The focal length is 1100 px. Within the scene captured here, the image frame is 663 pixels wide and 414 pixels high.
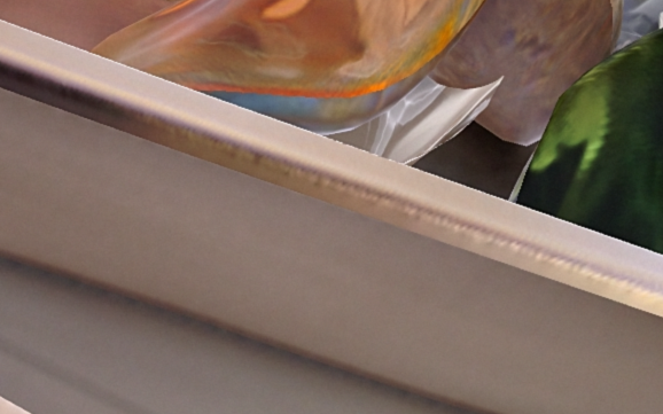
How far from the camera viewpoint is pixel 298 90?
41.6cm

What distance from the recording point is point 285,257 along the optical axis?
39.1 centimetres

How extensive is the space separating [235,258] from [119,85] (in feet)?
0.334

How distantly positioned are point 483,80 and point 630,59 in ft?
0.343

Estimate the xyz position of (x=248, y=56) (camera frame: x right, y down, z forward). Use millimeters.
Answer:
(-31, -57, 421)

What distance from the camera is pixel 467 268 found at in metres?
0.367

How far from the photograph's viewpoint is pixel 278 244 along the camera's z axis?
0.384 metres

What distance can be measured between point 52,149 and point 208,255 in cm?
6.8

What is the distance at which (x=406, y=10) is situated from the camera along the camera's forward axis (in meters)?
0.402

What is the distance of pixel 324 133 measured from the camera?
0.430 meters

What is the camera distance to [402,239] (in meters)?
0.362

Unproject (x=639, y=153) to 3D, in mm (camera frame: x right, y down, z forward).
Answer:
(120, -21, 421)

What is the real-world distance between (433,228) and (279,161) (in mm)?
49

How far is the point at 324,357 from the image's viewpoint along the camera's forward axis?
451 mm

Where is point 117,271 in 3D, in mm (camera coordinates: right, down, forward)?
(-83, 25, 434)

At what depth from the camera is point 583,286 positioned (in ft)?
1.082
